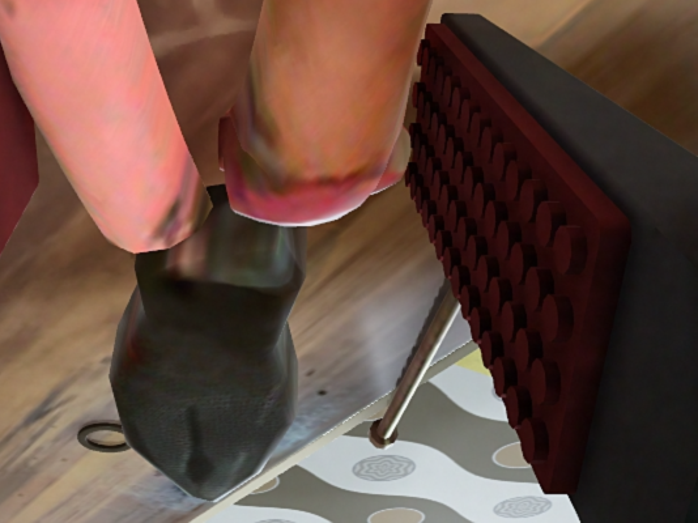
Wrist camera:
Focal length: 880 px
[request] Could you tell me the side and height adjustment to line the gripper up with the long brass bolt, in cm? No need to be exact. Number only. Use signs: + is left and down.
[reply] (-5, 11)
[request] In the hand cam, gripper up or down to aim squarely at the small washer ring?
[reply] down
[request] Is the small washer ring sitting left or right of the fingertips?
[reply] left
